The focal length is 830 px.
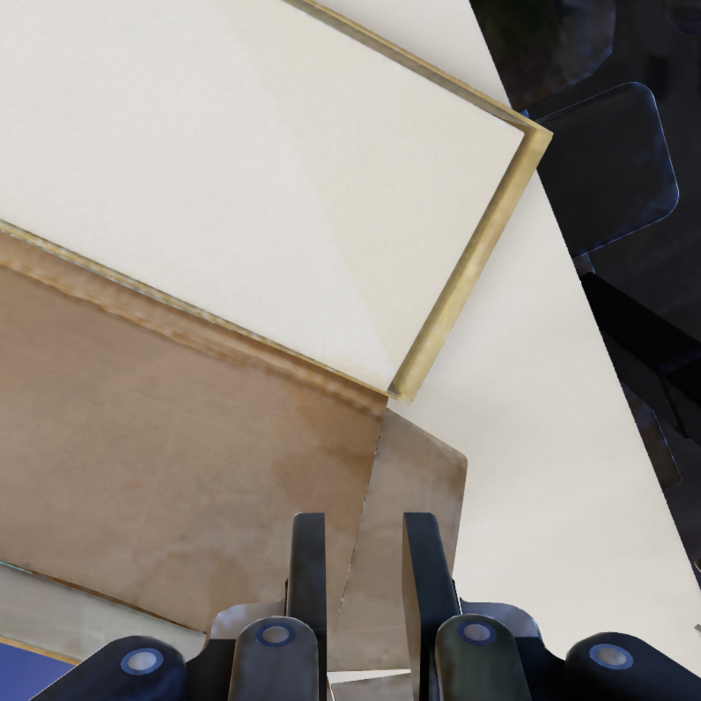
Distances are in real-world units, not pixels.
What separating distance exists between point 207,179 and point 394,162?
0.071m

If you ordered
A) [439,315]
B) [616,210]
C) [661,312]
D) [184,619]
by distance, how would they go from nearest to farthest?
[184,619] → [439,315] → [616,210] → [661,312]

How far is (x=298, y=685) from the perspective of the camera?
0.356ft

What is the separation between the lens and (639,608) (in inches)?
17.90

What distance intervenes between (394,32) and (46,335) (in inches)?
7.32

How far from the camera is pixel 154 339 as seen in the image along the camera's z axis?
32.4 centimetres

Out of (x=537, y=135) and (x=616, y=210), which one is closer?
(x=537, y=135)

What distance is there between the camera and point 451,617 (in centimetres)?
12.4

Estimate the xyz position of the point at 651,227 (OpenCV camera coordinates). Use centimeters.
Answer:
(41.2, -16.7, 116.5)

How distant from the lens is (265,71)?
0.310 metres

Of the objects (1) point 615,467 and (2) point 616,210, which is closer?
(1) point 615,467

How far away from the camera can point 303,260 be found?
33.1 centimetres

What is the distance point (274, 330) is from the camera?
0.340 metres

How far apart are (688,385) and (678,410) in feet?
0.171

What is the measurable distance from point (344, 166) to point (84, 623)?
0.614 feet

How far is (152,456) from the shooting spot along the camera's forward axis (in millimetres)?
299

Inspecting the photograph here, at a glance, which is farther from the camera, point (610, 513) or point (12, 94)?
point (610, 513)

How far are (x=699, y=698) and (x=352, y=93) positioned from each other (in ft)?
0.832

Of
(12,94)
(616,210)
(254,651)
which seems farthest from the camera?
(616,210)

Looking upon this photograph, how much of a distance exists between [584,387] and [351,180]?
16.6 centimetres

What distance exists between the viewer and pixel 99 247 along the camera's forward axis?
32.5cm

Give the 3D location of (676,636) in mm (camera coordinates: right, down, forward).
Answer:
(184, 161, 463)

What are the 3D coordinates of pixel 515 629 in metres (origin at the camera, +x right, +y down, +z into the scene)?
(0.026, 0.044, 0.129)
